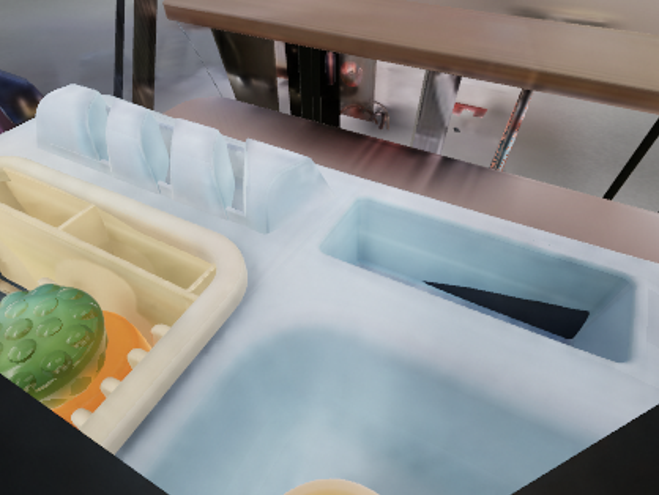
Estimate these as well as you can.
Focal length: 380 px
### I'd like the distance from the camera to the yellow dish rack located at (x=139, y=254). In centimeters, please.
13.9 cm

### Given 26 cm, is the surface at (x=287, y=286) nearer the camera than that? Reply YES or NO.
YES

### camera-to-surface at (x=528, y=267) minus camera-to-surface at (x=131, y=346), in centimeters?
2.7 cm

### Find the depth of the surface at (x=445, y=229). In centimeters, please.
14.1 cm

